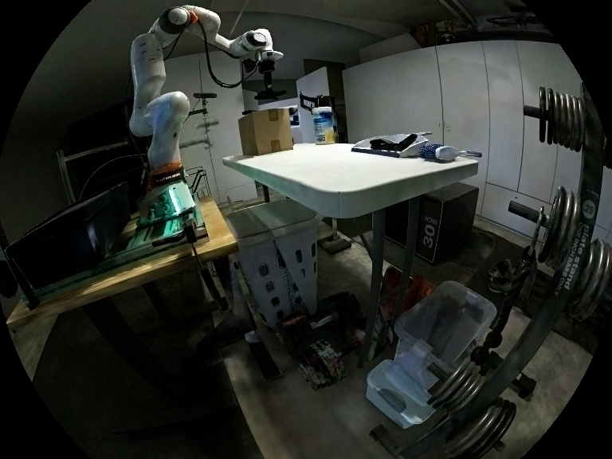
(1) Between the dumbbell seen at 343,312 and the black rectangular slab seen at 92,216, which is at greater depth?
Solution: dumbbell
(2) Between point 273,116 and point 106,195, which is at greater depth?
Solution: point 273,116
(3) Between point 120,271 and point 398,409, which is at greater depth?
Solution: point 398,409
